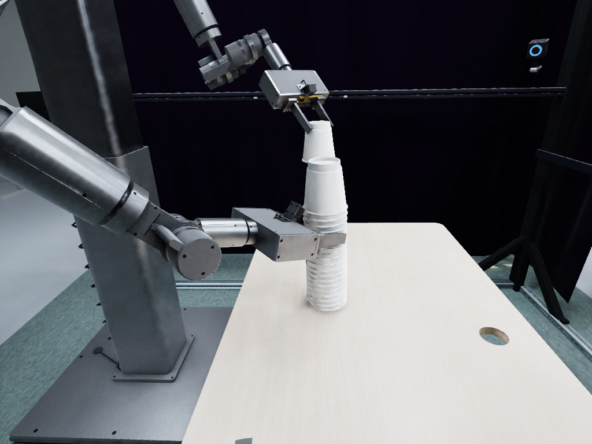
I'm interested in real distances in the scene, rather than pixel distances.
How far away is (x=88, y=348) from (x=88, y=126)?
2.485 feet

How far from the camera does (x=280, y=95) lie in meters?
0.79

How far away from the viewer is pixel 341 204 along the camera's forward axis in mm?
619

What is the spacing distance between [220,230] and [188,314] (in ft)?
2.74

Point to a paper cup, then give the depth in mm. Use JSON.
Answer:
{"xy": [323, 173], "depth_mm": 591}

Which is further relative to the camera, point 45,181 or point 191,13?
point 191,13

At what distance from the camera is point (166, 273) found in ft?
3.09

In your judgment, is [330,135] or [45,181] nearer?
[45,181]

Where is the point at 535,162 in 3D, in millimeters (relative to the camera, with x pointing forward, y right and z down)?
(2048, 1474, -368)

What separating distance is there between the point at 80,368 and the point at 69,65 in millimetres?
853

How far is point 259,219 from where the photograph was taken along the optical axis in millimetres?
574

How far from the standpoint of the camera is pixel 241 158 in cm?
202.2

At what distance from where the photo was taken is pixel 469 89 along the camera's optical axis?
1.58 m

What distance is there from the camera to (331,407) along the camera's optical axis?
1.616 feet

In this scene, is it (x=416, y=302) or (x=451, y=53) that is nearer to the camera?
(x=416, y=302)

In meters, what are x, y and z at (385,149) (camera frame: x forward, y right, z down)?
(1.906, 0.515, -0.415)

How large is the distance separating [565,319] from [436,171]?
989 millimetres

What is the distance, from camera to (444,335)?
2.042 feet
